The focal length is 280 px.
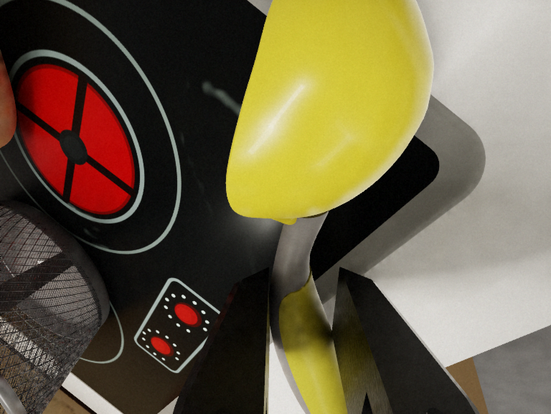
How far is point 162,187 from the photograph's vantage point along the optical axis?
10.7 cm

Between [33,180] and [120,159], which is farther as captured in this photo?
[33,180]

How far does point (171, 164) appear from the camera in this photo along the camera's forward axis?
0.329 feet

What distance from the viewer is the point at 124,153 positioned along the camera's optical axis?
0.347ft

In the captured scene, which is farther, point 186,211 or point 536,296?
point 186,211

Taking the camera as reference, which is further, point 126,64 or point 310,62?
point 126,64

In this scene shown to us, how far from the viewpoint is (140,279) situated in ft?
0.450

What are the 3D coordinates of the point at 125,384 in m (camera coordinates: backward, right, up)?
(-0.199, -0.105, -0.125)

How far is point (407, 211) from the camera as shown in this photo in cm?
7.9

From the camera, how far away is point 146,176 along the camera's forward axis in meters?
0.107

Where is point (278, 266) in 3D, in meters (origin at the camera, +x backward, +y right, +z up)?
(-0.069, 0.001, -0.014)

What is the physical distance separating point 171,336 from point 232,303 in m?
0.110

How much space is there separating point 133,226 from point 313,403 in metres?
0.096

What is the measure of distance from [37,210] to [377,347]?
162 mm

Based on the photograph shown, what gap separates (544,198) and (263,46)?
0.078 m

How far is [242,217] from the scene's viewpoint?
0.100 m

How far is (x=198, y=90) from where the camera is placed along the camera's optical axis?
0.085 m

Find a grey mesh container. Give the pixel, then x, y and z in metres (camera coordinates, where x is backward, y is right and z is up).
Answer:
(36,272), at (-0.117, -0.099, -0.027)
